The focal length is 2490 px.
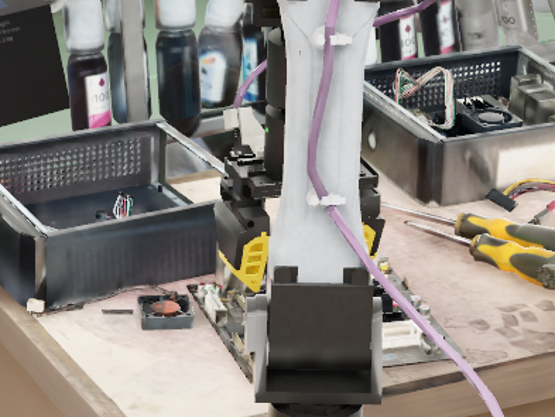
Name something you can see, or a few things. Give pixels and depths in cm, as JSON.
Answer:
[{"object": "empty black pc case", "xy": [119, 231], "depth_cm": 193.7}, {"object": "yellow handled screwdriver", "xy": [486, 248], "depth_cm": 202.5}, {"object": "red cable", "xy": [544, 219], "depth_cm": 209.0}]

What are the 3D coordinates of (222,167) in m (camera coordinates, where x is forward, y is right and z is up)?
(2.041, -0.045, 0.034)

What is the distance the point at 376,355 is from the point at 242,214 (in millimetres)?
269

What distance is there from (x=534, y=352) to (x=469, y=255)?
178 mm

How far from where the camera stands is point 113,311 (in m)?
1.926

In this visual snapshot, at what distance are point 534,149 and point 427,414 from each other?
39.2cm

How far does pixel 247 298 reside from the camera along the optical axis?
5.320ft

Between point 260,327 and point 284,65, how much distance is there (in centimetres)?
27.5

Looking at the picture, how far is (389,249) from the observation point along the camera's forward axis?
205.6cm

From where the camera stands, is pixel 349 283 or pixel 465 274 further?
pixel 465 274

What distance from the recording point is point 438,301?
1968mm

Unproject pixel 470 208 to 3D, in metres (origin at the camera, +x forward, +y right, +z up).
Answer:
(2.140, 0.166, 0.000)

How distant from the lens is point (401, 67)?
228.7 cm

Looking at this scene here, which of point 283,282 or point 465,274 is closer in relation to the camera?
point 283,282

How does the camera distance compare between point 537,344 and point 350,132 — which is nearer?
point 350,132

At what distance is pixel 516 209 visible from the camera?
214.0 centimetres

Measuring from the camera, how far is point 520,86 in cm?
230.4

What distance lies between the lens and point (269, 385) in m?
1.613
